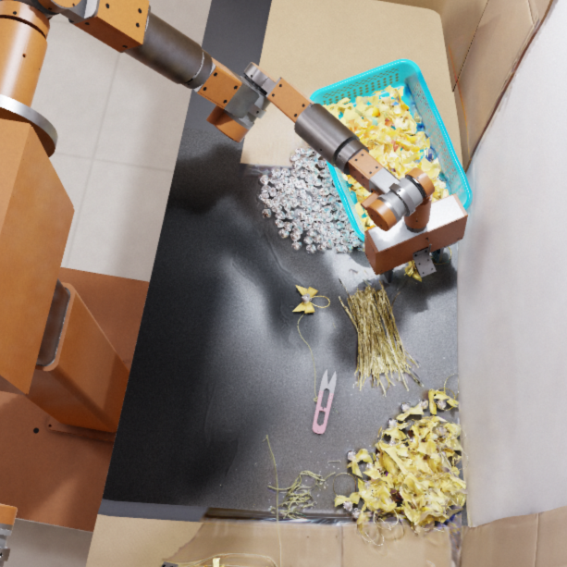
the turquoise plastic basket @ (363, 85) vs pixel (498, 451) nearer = pixel (498, 451)
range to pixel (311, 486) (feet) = 4.9
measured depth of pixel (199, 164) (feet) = 5.5
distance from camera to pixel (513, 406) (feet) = 4.1
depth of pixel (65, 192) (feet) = 4.0
